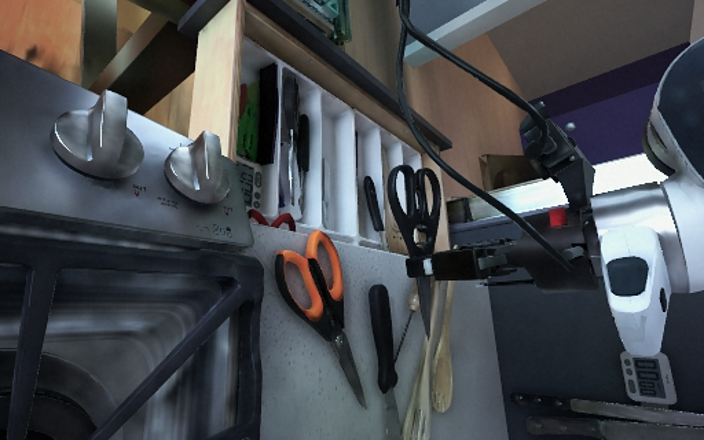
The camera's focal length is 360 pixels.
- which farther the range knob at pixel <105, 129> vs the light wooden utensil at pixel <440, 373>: the light wooden utensil
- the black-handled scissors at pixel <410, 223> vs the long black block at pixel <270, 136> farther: the long black block
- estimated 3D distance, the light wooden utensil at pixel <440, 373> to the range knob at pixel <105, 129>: 548 millimetres
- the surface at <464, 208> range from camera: 936 millimetres
